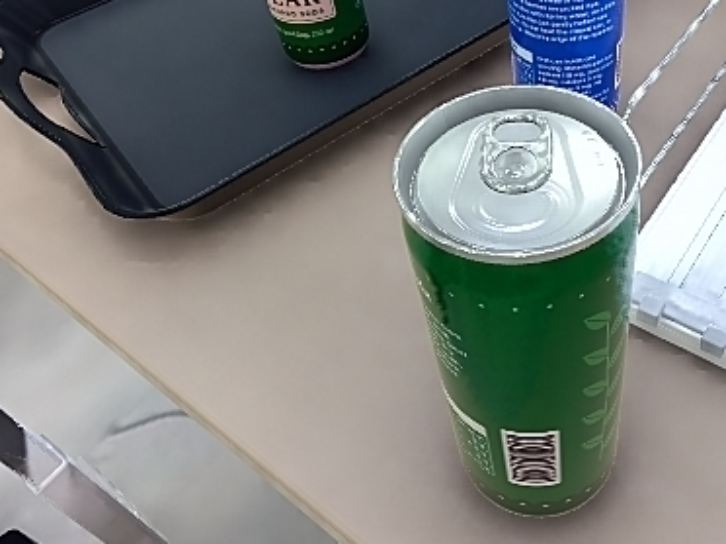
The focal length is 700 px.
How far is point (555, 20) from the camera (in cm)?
29.4
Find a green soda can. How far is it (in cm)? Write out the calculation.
Position in the image: (512, 176)
Edges: (420, 300), (631, 300)
Size in the image = 631 - 420 = 211 px
Physical size ≈ 4.7 cm
Depth = focal length · physical size / size in the image = 700 · 4.7 / 211 = 15.6 cm
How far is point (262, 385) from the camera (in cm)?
26.4
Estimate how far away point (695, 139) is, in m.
0.334
